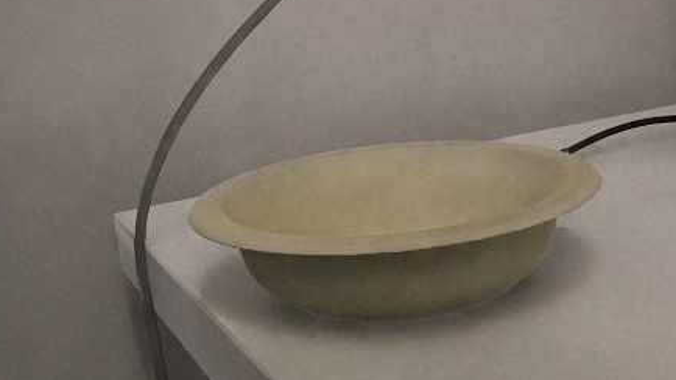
- Give me the range from the camera to the cream bowl at 418,263. Use inches. Number only.
= 15.4
- For my depth test, please say which of the spot at 256,369 and the spot at 172,324 is the farther object.
= spot at 172,324
- depth from camera for the spot at 569,218
Use inches. Number only.
= 20.2
- What's the distance to the spot at 436,310 from the camera position in inches? Number only.
= 16.1
- Find the distance between the spot at 572,363 and the camera. Use inches. Number only.
= 14.3
- What's the depth of the spot at 477,228 in this frame in inches? Number only.
= 14.9
- Give the depth of the spot at 454,315 relative to the camera. Use inches. Number only.
= 16.3
